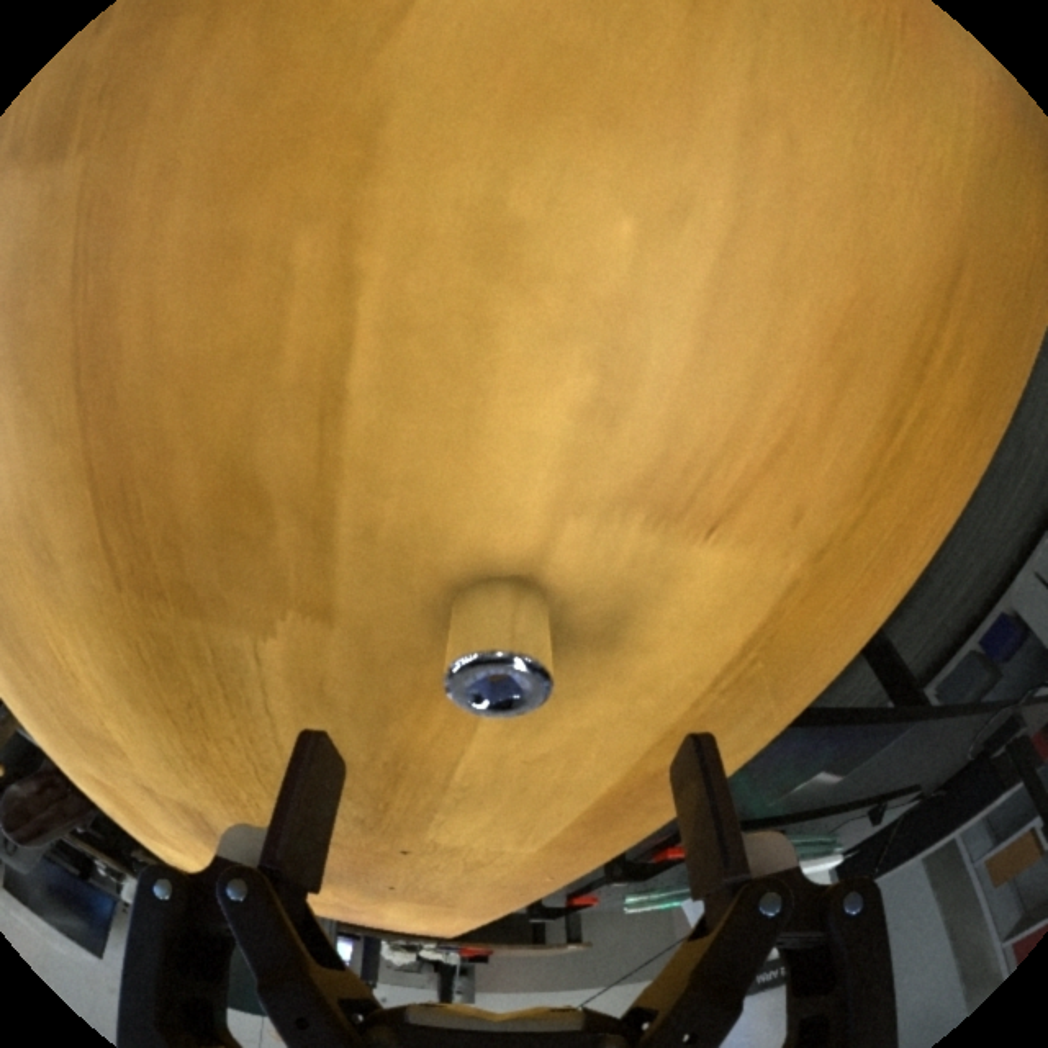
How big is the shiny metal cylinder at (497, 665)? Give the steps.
Physical size: about 3.8 cm
Endpoints: (497, 576), (497, 718)
Size in the image = 718 - 576 = 142 px
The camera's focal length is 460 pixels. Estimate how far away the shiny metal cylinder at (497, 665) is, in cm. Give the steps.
Distance = focal length * physical size / size in the image = 460 * 3.8 / 142 = 12.3 cm
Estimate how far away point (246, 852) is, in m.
0.066
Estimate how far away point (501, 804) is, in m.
0.207
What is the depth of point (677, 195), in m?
0.072
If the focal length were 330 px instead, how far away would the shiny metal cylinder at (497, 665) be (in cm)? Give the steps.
Distance = focal length * physical size / size in the image = 330 * 3.8 / 142 = 8.8 cm
